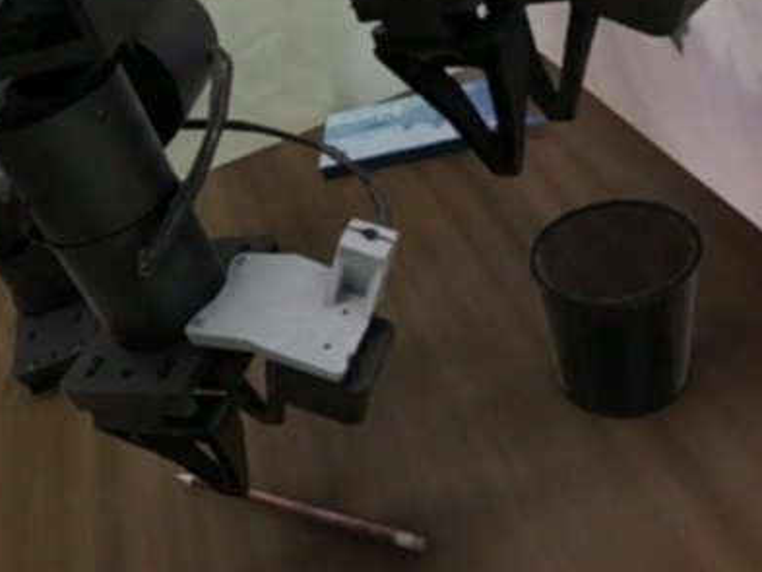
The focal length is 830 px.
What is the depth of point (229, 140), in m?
0.829
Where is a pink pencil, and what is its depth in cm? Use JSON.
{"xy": [346, 522], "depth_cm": 47.7}
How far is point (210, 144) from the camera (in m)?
0.330
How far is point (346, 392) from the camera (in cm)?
31.5
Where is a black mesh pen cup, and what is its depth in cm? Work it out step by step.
Location: (629, 357)
Edges: (598, 414), (621, 197)
Size in pixels = √((621 - 598)² + (414 - 197)²) = 218 px
Real size ≈ 12.5 cm
Depth = focal length · real size / size in pixels = 830 · 12.5 / 218 = 47.6 cm
